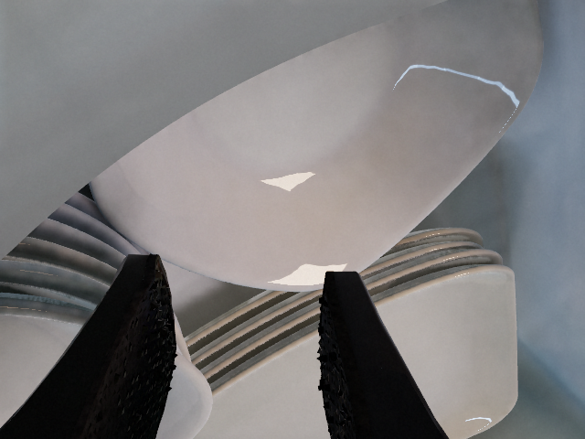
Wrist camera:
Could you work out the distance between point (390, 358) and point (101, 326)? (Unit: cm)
Roughly 4.2 centimetres in a straight line.
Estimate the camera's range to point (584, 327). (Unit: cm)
30.6 centimetres, roughly.
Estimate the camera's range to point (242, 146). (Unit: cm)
Depth: 18.4 centimetres.
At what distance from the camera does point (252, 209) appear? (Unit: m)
0.193 metres or so.
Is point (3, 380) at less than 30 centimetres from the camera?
yes
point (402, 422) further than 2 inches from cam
yes
